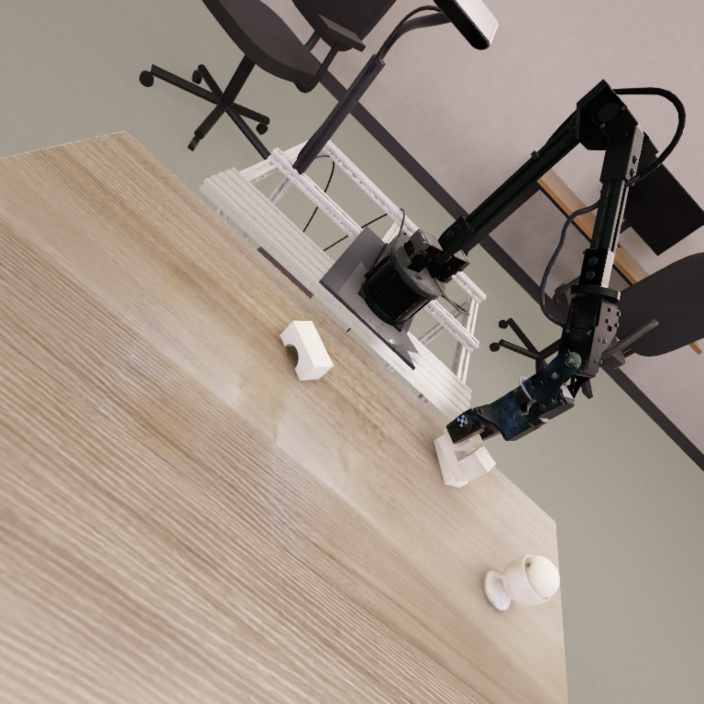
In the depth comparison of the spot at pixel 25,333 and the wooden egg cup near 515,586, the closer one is the spot at pixel 25,333.
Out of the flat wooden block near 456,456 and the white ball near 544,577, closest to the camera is the white ball.
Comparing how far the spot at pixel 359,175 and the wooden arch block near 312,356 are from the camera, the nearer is the wooden arch block near 312,356.
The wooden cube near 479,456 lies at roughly 0.589 metres from the camera.
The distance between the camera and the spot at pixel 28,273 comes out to 0.410 metres.
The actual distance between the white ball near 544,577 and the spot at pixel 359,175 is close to 0.805 metres.
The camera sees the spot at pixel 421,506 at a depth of 0.561 metres.
